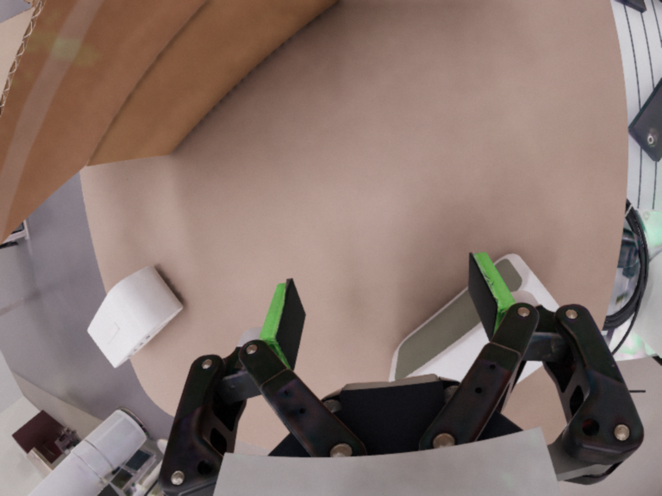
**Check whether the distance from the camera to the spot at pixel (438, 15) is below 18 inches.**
yes

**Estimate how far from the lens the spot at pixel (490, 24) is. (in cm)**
about 18.7 centimetres

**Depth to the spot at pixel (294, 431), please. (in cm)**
about 8.0 centimetres

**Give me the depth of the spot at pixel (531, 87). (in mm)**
about 195 millimetres

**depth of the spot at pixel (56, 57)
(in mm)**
about 65 millimetres

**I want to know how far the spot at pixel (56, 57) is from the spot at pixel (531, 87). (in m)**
about 0.280 metres

